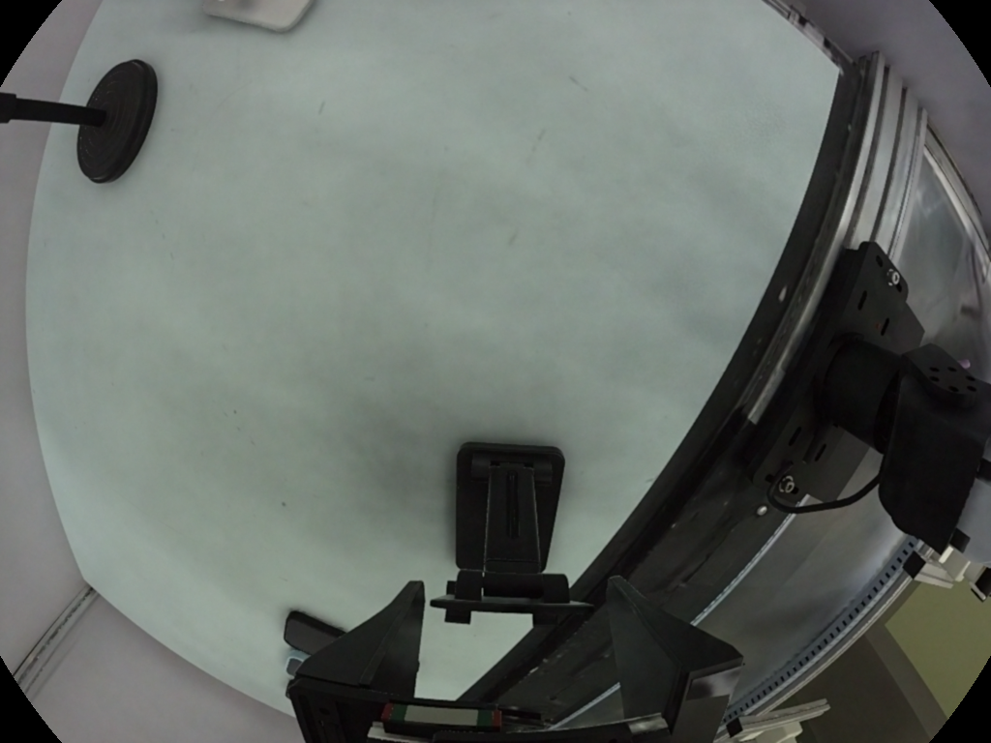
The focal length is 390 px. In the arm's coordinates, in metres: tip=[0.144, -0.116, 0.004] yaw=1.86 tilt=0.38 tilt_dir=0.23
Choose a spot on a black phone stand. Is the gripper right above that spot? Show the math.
Black phone stand: pixel (509, 494)
Spot straight below the gripper: (516, 601)
Gap right in the picture ≈ -0.003 m
Gap up in the picture ≈ 0.021 m
Picture right, in the arm's axes = (cos(yaw), sin(yaw)) = (cos(1.86), sin(1.86)) = (-0.285, 0.958)
Picture up, in the arm's axes = (-sin(yaw), cos(yaw)) = (-0.958, -0.285)
Move = gap right × picture right + gap up × picture up = -0.003 × (-0.285, 0.958) + 0.021 × (-0.958, -0.285) = (-0.019, -0.009) m
Goal = tip + move = (0.144, -0.116) + (-0.019, -0.009) = (0.125, -0.125) m
Distance to move = √((-0.019)² + (-0.009)²) = 0.021 m
Lined up (within 0.02 m)? 0.021 ≥ 0.02, so no
